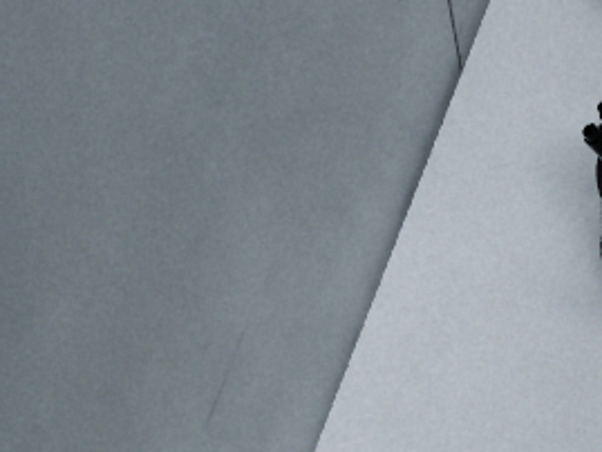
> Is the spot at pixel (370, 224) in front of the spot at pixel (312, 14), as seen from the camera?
no
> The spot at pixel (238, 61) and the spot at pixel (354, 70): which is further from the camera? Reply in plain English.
The spot at pixel (354, 70), by depth.
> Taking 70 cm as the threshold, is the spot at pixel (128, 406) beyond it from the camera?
no
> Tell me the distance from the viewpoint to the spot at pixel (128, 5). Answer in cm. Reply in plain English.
42.1 cm or so.
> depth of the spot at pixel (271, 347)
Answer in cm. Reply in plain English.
63.5 cm from the camera.
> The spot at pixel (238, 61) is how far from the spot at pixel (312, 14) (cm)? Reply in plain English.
That's roughly 6.9 cm.
